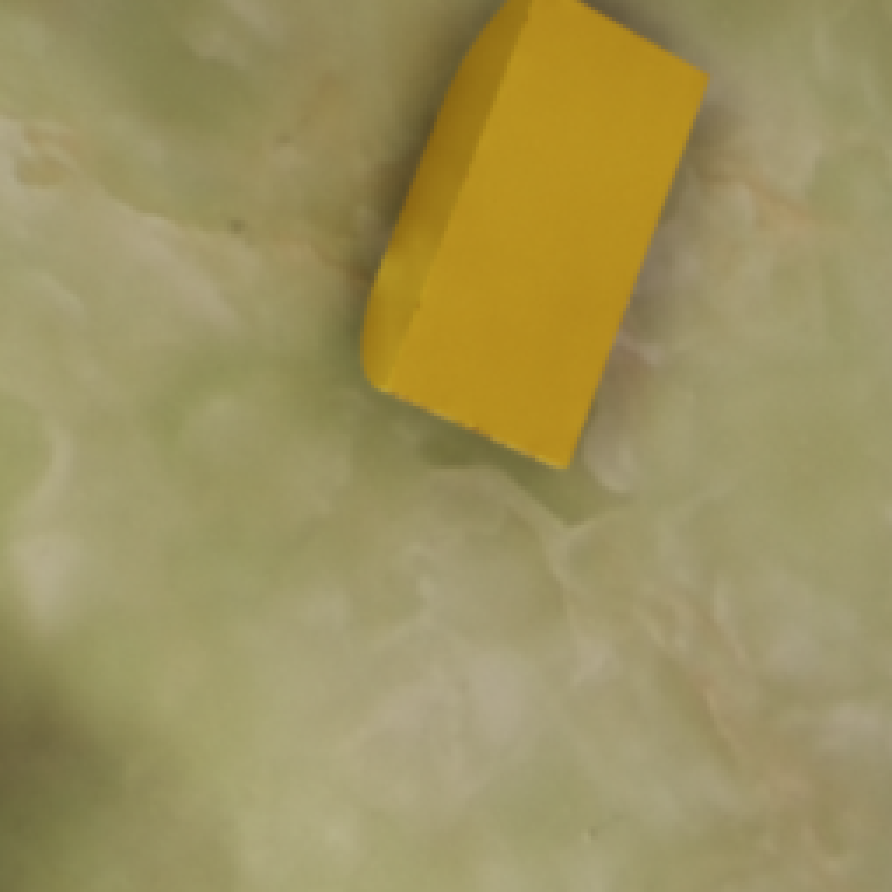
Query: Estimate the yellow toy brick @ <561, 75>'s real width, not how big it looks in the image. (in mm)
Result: 36 mm.
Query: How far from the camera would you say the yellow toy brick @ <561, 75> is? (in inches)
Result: 11.8 in.
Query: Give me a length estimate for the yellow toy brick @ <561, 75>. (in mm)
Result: 64 mm.
